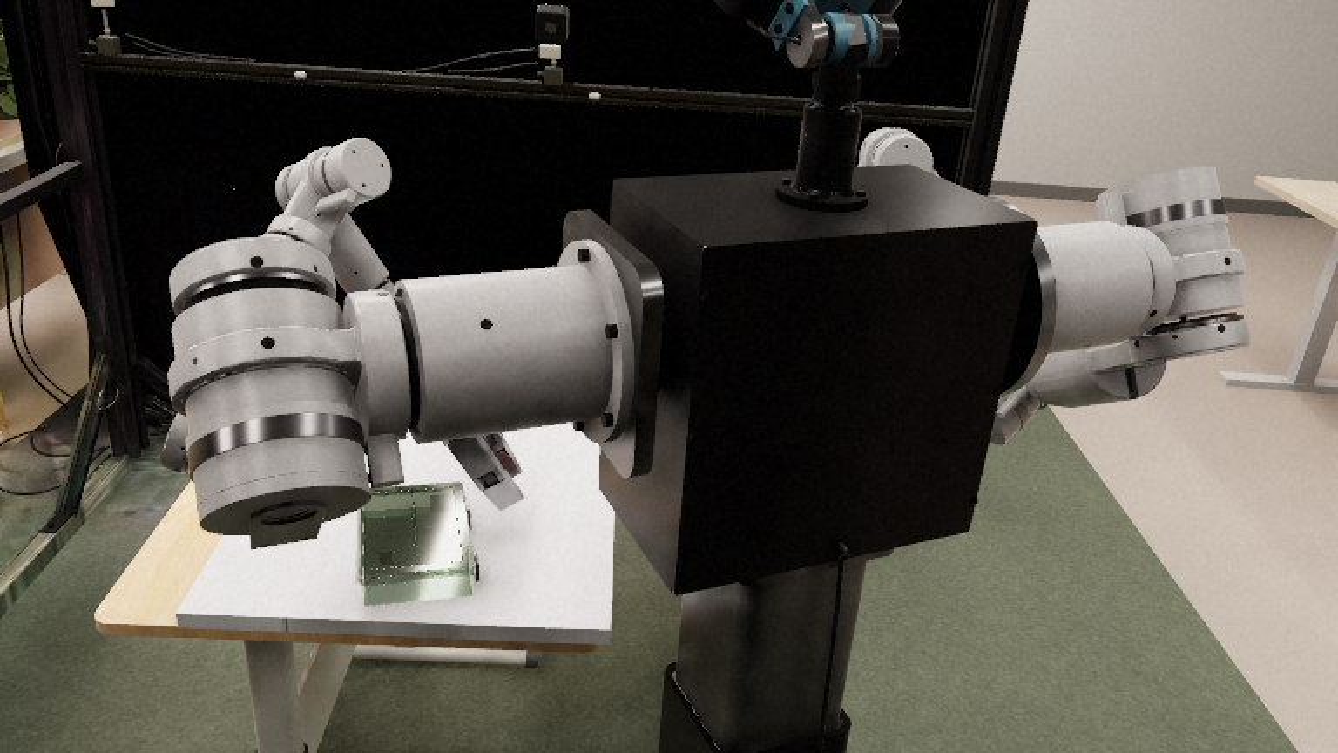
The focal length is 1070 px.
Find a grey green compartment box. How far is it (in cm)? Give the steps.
Position in the image: (413, 544)
Edge pixels: (357, 548), (470, 537)
Span in pixels = √((470 − 357)² + (548 − 537)²) = 114 px
Real span ≈ 13.4 cm
Depth = focal length × real span ÷ span in pixels = 1070 × 13.4 ÷ 114 = 125.8 cm
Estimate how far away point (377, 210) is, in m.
2.665
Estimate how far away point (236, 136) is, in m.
2.585
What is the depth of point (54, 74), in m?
2.328
